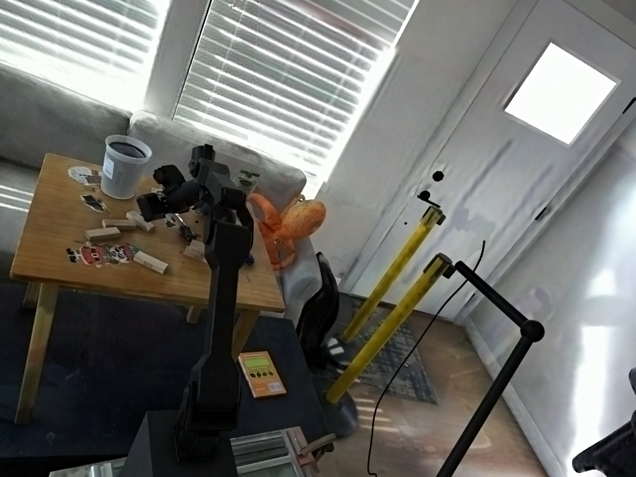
distance from camera to the wooden block at <97, 232>? Give it in centimetres. Reply in plain English.

I'd estimate 109 cm.

Quick one: the barrier post at <338, 350> or the translucent plastic cup at <116, 180>, which is farther out from the camera? Reply in plain English.

The barrier post is further away.

What's the depth of the point at <139, 360> in this frame? Give it in centimetres. Reply in plain English.

152 cm or so.

What's the length of the vector from the book at <258, 368> to the point at <368, 464>? Give it in centimetres. Reply in plain English.

~61 cm

If I'm looking through this camera, how far away is the point at <333, 421>? Give it in centimetres. Reply in plain English.

I'd say 216 cm.

Is it the point at <11, 288> or the point at <368, 464> that's farther from the camera? Reply in plain English.

It would be the point at <11, 288>.

Is the book at <258, 368> more distant from the camera than 100 cm? Reply YES or NO.

YES

